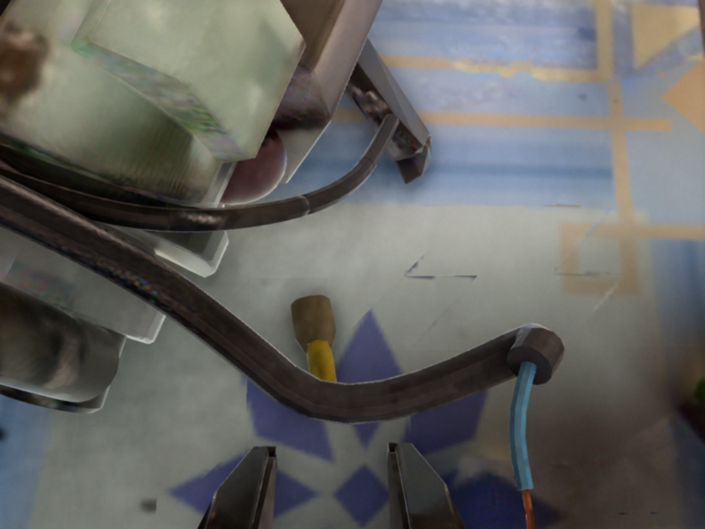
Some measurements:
the surface at column 95, row 379 range from camera	12.4 cm
the black cable near column 233, row 335 depth value	10.7 cm
the surface at column 418, row 523 camera depth	11.0 cm
the surface at column 78, row 105 distance to camera	10.5 cm
point-to-point distance the surface at column 311, row 140–the black cable near column 233, row 335	6.1 cm
the surface at column 191, row 266 camera depth	15.7 cm
the surface at column 311, row 140 camera depth	15.3 cm
